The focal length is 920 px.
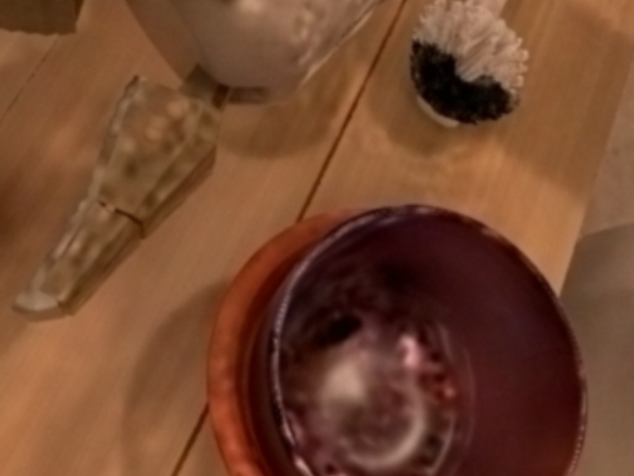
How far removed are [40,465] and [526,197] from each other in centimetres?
31.1

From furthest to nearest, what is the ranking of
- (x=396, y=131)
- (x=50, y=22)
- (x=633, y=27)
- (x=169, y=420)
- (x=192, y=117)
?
(x=633, y=27), (x=396, y=131), (x=169, y=420), (x=50, y=22), (x=192, y=117)

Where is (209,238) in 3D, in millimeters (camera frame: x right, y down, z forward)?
(-53, 0, 450)

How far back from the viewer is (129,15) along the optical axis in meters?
0.47

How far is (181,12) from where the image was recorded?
0.31 m

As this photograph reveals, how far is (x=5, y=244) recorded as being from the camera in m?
0.41

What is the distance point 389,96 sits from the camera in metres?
0.53

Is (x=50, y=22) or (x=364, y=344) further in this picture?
(x=364, y=344)

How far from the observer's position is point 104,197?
0.30 metres

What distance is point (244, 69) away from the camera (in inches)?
12.43

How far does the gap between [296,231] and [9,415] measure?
0.14 metres

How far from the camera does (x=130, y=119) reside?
11.96 inches

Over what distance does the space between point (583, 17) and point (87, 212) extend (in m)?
0.42

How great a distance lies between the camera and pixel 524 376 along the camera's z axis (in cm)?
42.1

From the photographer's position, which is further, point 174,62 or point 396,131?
point 396,131

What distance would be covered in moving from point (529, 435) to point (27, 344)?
0.737 ft

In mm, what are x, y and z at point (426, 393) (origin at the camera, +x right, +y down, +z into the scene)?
(52, 74, 438)
